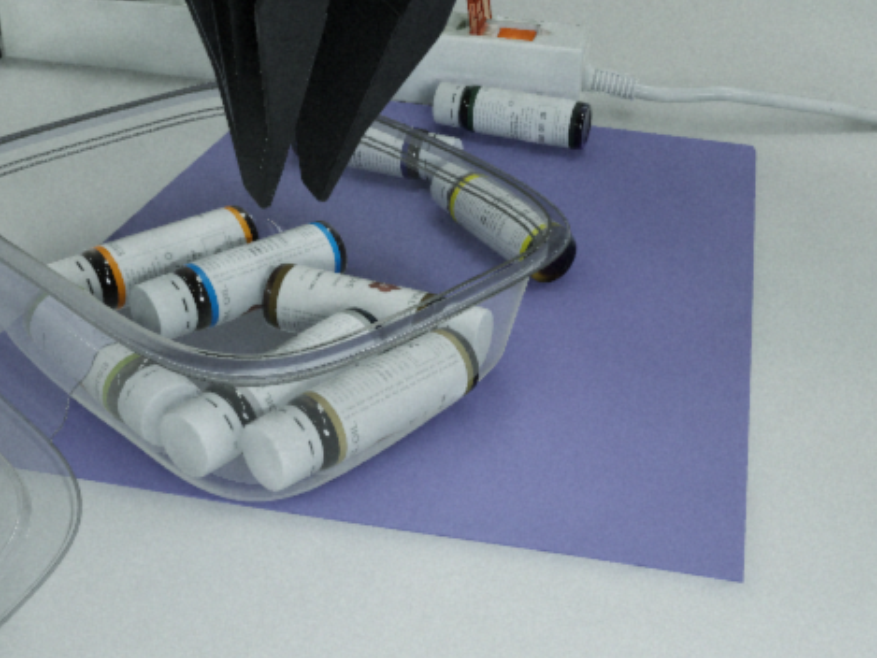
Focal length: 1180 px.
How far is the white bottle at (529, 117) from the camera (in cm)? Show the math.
Physical span ≈ 6.6 cm
Edges: (460, 106), (590, 127)
Apparent span = √((590 − 460)² + (127 − 106)²) = 132 px
Distance from the camera = focal length × physical span / apparent span = 1180 × 6.6 / 132 = 59.0 cm
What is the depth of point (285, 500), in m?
0.343
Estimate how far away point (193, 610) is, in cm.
30.5
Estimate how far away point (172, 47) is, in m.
0.638
